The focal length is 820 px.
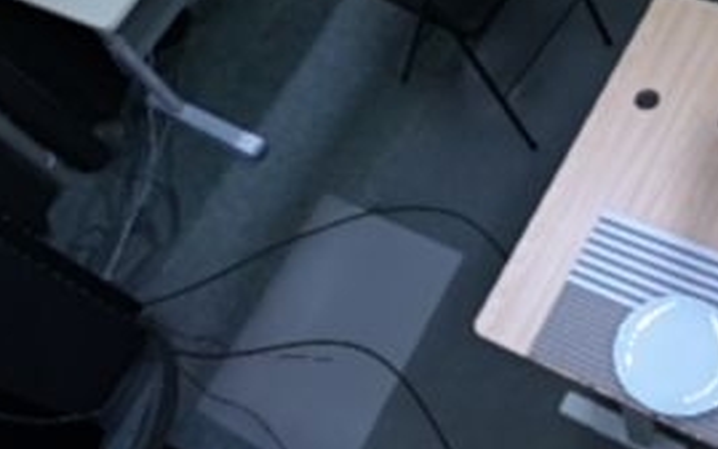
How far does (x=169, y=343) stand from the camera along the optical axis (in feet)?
7.870

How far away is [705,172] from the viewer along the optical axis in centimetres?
141.2

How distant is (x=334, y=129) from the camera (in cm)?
256.4

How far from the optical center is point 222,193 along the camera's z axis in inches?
102.26

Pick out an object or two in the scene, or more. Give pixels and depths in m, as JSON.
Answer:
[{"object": "plate", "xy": [708, 356], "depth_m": 1.260}, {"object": "striped placemat", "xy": [655, 260], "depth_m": 1.369}]

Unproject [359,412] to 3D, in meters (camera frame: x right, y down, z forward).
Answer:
(0.007, 0.491, 2.118)

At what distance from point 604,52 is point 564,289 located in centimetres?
119.8

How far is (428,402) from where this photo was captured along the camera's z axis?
2.068 metres

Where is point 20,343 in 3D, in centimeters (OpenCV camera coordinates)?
(-79.7, 28.7, 203.5)

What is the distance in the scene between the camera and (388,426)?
6.810 feet

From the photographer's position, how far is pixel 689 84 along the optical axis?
1502mm

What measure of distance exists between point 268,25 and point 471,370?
1.440 metres

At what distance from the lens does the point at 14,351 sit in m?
2.031
